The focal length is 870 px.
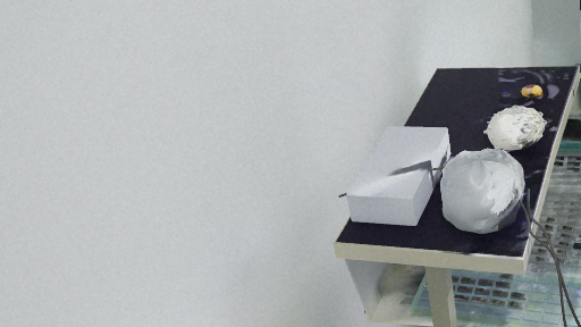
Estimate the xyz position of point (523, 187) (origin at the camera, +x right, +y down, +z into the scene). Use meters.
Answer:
(0.427, 0.045, 1.601)

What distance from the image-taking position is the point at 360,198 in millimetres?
1619

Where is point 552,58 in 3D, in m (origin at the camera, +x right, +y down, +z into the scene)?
(1.033, -0.415, 3.450)

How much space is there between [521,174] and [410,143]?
24.9cm

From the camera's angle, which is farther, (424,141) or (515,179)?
(424,141)

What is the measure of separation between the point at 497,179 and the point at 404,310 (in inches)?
13.96

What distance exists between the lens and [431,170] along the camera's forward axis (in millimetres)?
1679

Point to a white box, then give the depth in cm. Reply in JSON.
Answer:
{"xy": [406, 194], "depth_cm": 158.6}

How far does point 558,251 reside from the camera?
1727 mm

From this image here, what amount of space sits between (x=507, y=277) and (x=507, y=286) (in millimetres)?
28

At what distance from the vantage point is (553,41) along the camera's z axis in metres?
3.411

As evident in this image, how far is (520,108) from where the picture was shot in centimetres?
182.8

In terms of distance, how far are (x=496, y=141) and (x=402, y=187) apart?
0.284m

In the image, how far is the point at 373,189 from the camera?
5.331ft

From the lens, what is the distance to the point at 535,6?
3.364 m

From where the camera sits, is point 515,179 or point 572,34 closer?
point 515,179

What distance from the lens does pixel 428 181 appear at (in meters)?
1.661
